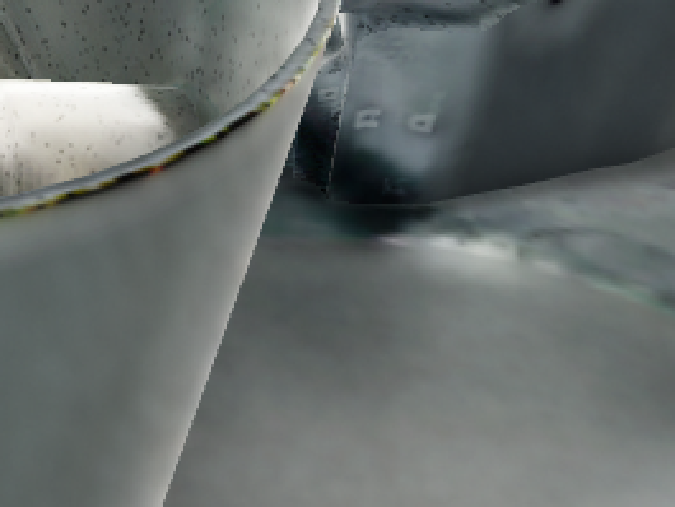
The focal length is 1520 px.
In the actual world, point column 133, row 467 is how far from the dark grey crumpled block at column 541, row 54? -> 195 millimeters.
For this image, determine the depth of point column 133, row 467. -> 234 millimeters.
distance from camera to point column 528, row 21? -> 377 millimeters.
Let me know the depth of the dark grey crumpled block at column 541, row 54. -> 388 millimeters.
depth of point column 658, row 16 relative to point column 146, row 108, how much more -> 134 millimeters.
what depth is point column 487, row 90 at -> 388 millimeters.
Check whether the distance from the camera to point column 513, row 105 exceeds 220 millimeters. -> Yes.
